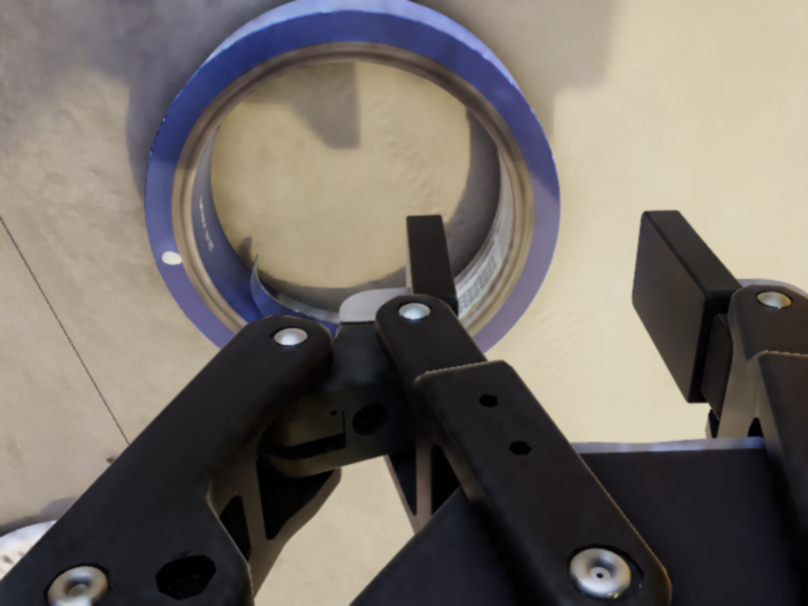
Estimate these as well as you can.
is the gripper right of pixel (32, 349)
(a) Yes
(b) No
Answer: a
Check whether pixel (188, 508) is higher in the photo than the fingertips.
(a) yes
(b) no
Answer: b
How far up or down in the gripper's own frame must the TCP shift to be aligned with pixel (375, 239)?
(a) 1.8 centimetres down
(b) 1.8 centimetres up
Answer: a
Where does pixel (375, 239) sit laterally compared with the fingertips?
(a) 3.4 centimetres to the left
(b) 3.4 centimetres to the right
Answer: a
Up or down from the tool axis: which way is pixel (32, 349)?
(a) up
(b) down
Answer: b
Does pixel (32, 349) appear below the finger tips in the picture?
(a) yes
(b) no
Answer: a
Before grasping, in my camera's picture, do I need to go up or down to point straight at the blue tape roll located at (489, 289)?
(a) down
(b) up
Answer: a
